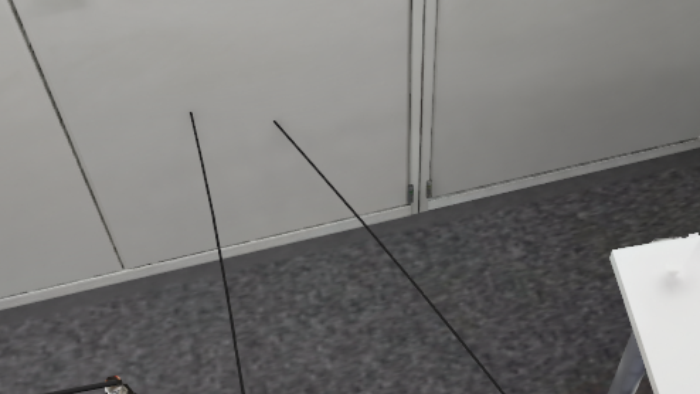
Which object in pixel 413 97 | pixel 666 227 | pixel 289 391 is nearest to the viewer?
pixel 413 97

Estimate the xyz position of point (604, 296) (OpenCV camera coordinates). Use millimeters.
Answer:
(536, 211, 2534)

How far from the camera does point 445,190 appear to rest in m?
2.606

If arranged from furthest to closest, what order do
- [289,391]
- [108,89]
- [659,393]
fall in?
[289,391]
[108,89]
[659,393]

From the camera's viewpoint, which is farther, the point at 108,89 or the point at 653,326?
the point at 108,89

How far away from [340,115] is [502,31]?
341 millimetres

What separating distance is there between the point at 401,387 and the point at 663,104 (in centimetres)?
80.7

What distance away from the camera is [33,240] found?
2370mm

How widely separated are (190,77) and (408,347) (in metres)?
0.779

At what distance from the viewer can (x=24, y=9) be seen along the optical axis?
5.998ft

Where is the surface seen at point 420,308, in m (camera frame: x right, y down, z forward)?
(0.148, 0.235, 2.535)

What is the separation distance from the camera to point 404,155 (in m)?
2.441

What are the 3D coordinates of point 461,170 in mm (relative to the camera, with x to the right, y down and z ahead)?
(236, -56, 2551)

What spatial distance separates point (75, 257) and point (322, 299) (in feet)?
1.710

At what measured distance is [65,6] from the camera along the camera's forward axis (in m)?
1.845

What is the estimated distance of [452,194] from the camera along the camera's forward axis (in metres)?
2.629

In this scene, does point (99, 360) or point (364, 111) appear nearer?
point (364, 111)

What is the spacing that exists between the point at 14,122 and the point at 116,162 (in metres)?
0.230

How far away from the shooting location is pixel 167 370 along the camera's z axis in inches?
97.72

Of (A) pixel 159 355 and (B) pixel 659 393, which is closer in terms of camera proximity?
(B) pixel 659 393

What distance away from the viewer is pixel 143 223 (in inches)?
95.11

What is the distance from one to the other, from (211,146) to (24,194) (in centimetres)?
35.9

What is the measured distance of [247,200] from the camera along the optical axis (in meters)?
2.439
